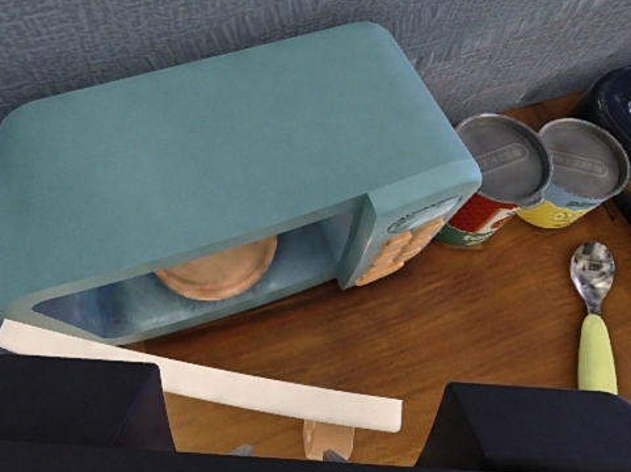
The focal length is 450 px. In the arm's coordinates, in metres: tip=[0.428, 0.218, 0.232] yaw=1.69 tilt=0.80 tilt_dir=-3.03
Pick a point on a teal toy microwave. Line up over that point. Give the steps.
Teal toy microwave: at (323, 101)
Spot straight below the gripper: (284, 437)
Gap right in the image ≈ 0.008 m
Gap up in the image ≈ 0.152 m
Image right, in the arm's axes = (cos(yaw), sin(yaw)) = (cos(1.69), sin(1.69)) = (-0.119, 0.993)
Image up, in the arm's axes = (-sin(yaw), cos(yaw)) = (-0.993, -0.119)
Move = gap right · image right + gap up · image up = 0.008 · (-0.119, 0.993) + 0.152 · (-0.993, -0.119) = (-0.152, -0.010) m
Target = tip + move = (0.428, 0.218) + (-0.152, -0.010) = (0.276, 0.208) m
Length of the move = √((-0.152)² + (-0.010)²) = 0.152 m
Lined up before moving (within 0.02 m)? 0.152 ≥ 0.02, so no
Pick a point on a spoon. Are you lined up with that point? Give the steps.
Spoon: at (592, 256)
Spot straight below the gripper: (284, 437)
Gap right in the image ≈ 0.226 m
Gap up in the image ≈ 0.135 m
Image right, in the arm's axes = (cos(yaw), sin(yaw)) = (cos(1.69), sin(1.69)) = (-0.119, 0.993)
Image up, in the arm's axes = (-sin(yaw), cos(yaw)) = (-0.993, -0.119)
Move = gap right · image right + gap up · image up = 0.226 · (-0.119, 0.993) + 0.135 · (-0.993, -0.119) = (-0.161, 0.208) m
Target = tip + move = (0.428, 0.218) + (-0.161, 0.208) = (0.267, 0.426) m
Length of the move = √((-0.161)² + 0.208²) = 0.263 m
Lined up (within 0.02 m)? 0.263 ≥ 0.02, so no
